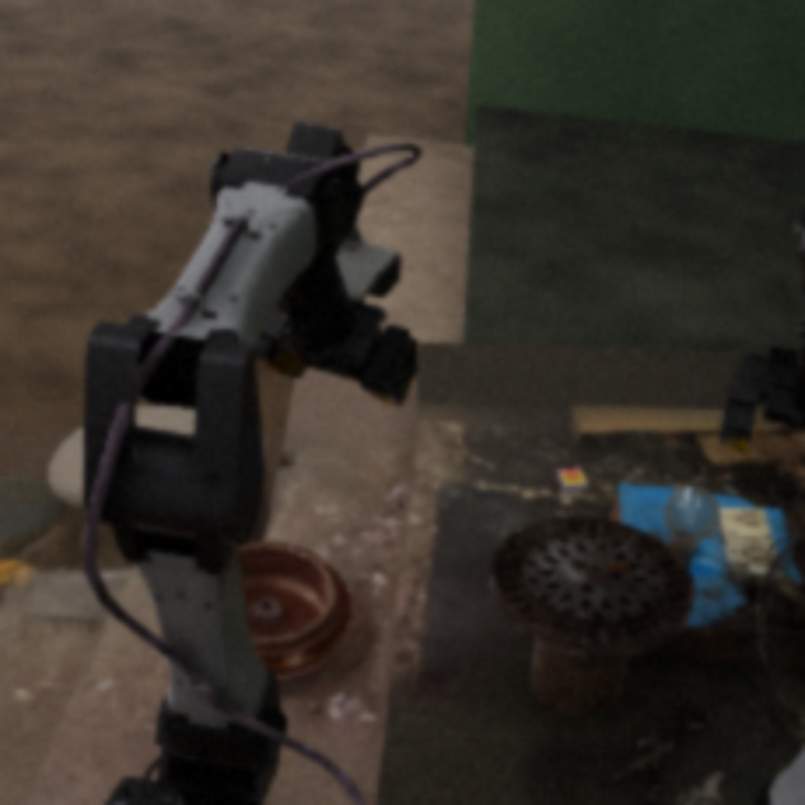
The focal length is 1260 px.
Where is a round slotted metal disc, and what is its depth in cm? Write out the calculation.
Pixel: (554, 554)
Edges: (490, 588), (696, 588)
Span in the image = 696 - 490 = 206 px
Real span ≈ 19.2 cm
Distance from the camera = focal length * real span / span in the image = 1260 * 19.2 / 206 = 117.4 cm
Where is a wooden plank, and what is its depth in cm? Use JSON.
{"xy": [586, 425], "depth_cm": 155.7}
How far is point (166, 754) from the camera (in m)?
0.957
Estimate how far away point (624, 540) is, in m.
1.208
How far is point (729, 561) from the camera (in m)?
1.340
